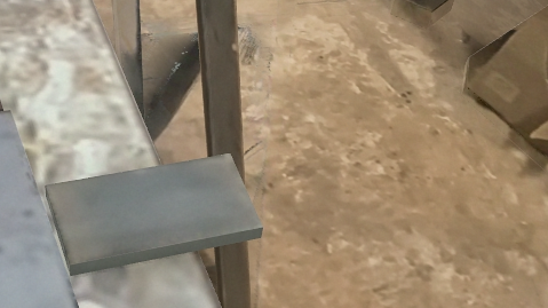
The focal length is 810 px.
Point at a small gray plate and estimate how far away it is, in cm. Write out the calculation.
Pixel: (215, 198)
Edges: (56, 231), (248, 192)
Size in the image = √((248 − 56)² + (231 − 192)²) = 196 px
Actual size ≈ 5.5 cm
Depth = focal length × actual size ÷ size in the image = 810 × 5.5 ÷ 196 = 22.7 cm
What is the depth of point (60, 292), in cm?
20.4
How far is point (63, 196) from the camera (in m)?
0.227
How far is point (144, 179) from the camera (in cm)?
23.6
